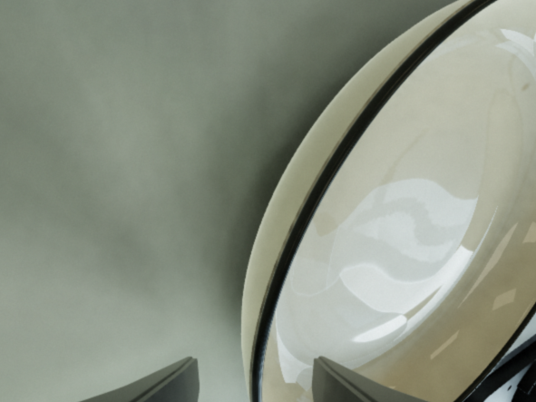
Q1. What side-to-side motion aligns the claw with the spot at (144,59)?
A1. 0.9 in to the left.

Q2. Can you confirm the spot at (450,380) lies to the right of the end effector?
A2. Yes.

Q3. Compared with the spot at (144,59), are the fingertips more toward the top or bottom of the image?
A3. Bottom.

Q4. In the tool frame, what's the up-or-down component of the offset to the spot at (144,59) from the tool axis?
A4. 3.1 in up.

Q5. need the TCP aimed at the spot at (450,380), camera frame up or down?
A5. Down.

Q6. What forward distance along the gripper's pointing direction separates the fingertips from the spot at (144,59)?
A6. 0.5 in.

